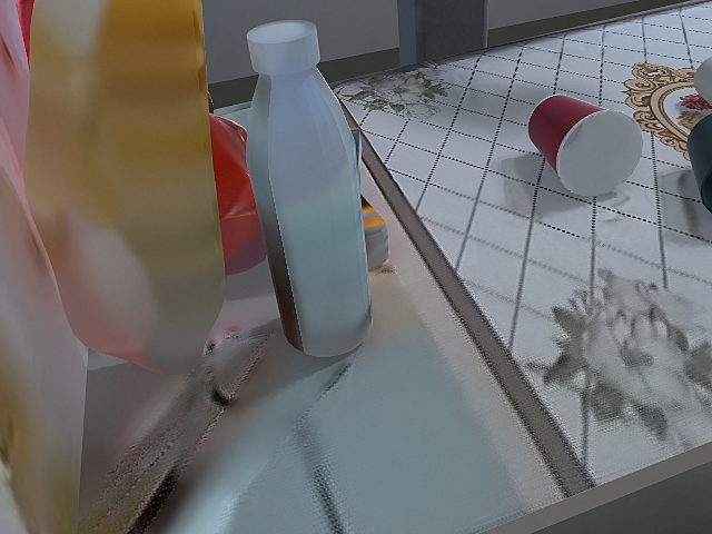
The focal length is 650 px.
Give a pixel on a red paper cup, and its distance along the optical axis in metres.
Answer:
[591, 161], 0.692 metres

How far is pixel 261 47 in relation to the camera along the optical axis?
14.77 inches

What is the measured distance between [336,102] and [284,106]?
0.125 ft

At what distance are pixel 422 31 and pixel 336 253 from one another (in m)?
0.866

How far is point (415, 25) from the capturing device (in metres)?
1.193

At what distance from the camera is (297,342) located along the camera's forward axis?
0.505 m

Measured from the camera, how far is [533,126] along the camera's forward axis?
697 mm

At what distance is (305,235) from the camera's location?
0.434 meters

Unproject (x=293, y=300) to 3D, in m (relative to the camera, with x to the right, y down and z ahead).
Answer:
(-0.046, 0.025, 0.476)

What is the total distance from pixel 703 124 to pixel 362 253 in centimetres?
39.5

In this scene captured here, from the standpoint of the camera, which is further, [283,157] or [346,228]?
[346,228]

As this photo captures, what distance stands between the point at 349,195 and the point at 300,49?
3.97 inches

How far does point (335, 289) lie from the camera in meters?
0.466

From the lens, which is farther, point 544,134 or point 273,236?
point 544,134

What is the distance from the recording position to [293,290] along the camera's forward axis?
0.469m

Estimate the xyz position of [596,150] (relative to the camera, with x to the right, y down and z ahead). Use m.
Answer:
(0.257, -0.124, 0.694)

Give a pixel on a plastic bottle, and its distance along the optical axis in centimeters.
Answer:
(334, 287), 46.5 centimeters

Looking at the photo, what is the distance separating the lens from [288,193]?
1.360 feet

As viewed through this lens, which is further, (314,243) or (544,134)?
(544,134)
